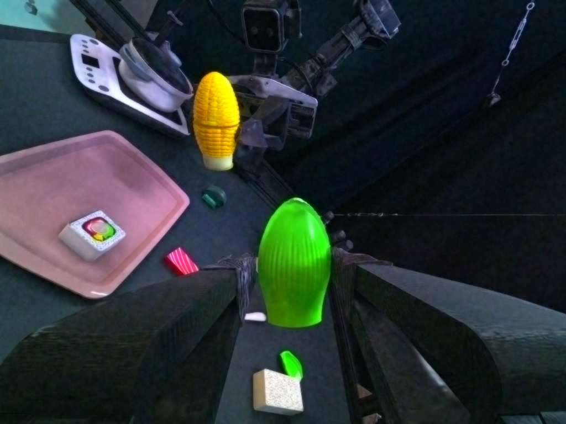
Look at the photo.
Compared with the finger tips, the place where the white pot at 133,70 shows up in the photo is higher.
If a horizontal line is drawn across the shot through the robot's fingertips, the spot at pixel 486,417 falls below it.
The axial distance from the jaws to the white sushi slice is 109 mm.
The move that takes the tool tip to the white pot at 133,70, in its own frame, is 239 mm to the left, 127 mm up and 343 mm forward.
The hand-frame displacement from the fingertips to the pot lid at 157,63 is 212 mm to the left, 141 mm up and 370 mm forward.
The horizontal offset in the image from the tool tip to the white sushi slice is 183 mm to the left.
